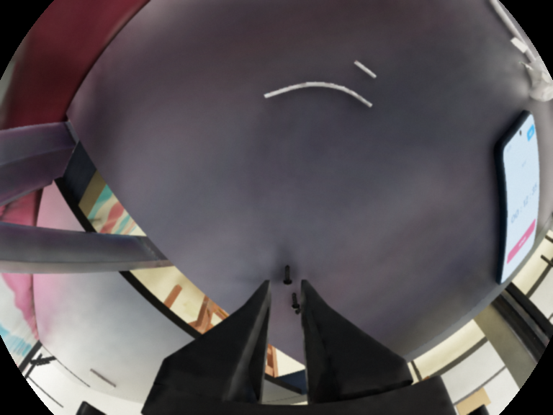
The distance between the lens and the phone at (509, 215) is 91 mm.
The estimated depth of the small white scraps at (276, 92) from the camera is 80 mm.
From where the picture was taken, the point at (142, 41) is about 70 mm away.
